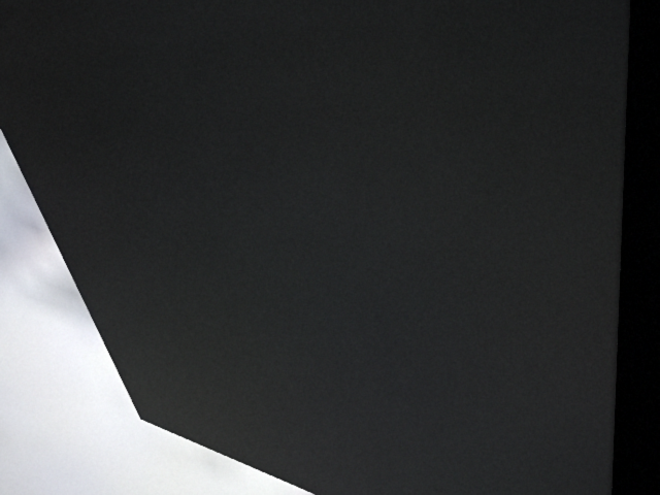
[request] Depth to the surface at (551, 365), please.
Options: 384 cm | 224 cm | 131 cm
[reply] 131 cm
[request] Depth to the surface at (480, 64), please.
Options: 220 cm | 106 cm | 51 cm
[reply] 106 cm
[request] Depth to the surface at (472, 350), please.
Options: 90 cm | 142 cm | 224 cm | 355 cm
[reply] 142 cm
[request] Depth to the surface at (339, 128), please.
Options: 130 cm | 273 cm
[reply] 130 cm
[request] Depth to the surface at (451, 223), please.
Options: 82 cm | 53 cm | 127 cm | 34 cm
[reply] 127 cm
